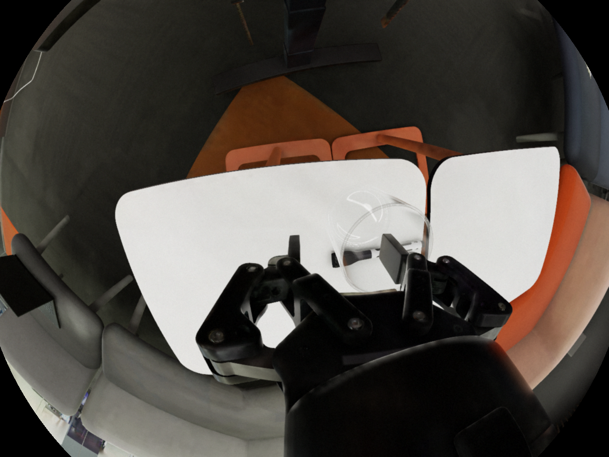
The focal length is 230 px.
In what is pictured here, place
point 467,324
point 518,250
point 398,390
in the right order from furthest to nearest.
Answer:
point 518,250
point 467,324
point 398,390

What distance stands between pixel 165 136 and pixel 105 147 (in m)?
0.36

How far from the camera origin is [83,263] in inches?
35.52

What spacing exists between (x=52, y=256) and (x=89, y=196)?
79.2cm

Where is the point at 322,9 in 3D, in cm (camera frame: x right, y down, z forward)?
(3.4, -41.9, 28.5)

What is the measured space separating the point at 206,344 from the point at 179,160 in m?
0.91

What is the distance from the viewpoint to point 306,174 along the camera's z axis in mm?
227

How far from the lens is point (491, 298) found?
7.8 centimetres

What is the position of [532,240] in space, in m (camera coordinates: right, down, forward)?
(0.479, 0.024, 0.298)

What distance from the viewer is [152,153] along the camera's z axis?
2.464 ft

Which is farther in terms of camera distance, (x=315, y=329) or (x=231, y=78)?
(x=231, y=78)

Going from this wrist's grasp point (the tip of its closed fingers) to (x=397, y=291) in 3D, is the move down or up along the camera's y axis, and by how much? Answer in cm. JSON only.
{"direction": "down", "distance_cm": 1.9}

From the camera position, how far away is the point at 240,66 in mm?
606

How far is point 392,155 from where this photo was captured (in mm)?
839

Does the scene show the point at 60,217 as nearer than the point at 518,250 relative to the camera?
No

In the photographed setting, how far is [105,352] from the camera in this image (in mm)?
572

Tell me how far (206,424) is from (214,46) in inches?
70.78

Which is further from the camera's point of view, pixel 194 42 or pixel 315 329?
pixel 194 42

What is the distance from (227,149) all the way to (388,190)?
0.71 m

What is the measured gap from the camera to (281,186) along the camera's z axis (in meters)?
0.23

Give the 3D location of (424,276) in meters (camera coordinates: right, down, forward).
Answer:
(0.057, 0.023, 0.095)

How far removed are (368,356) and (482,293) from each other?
69 mm

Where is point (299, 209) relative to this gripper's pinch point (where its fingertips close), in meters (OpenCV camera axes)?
(-0.033, -0.031, 0.068)

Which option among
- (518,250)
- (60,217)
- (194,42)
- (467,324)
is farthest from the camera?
(60,217)

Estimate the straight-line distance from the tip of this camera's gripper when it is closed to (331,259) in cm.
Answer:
9.8

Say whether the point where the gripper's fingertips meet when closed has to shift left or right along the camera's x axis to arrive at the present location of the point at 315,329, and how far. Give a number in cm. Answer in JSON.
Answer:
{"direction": "left", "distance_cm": 2.4}

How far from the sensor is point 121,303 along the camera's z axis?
40.21 inches
